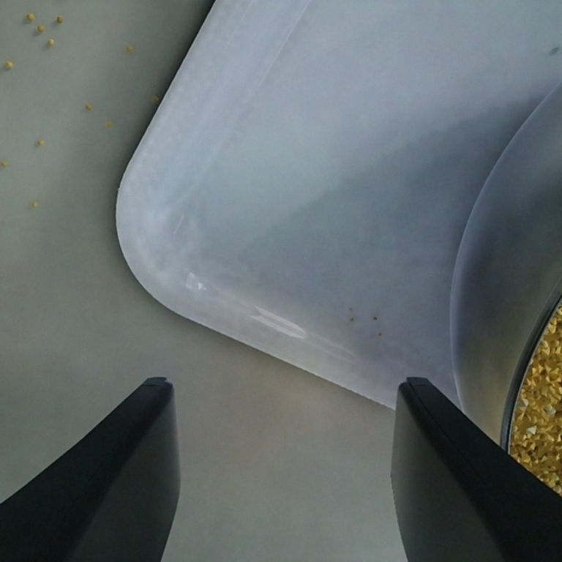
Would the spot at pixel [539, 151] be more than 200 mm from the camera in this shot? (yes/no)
no
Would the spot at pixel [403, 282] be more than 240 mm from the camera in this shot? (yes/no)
no
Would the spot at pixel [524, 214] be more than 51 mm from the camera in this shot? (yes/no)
yes
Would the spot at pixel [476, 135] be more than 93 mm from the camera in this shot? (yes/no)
yes
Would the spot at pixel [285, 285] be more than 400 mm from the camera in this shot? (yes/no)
no
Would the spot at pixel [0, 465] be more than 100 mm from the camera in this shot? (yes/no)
yes
